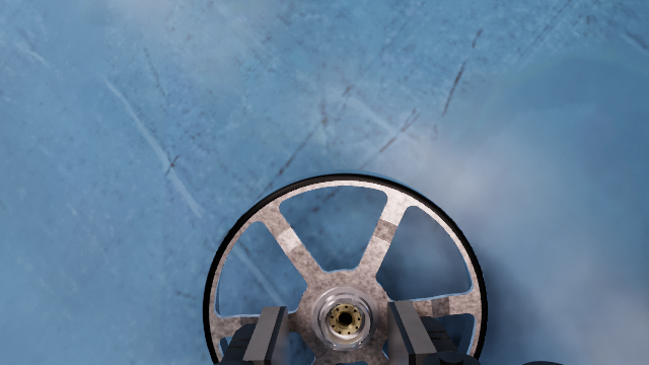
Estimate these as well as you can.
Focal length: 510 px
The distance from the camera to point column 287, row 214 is 19 cm.
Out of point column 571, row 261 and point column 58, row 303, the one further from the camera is point column 58, row 303.
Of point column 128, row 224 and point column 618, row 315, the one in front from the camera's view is point column 618, row 315.
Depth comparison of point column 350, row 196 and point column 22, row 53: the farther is point column 22, row 53.
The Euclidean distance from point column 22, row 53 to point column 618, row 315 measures 26 cm.
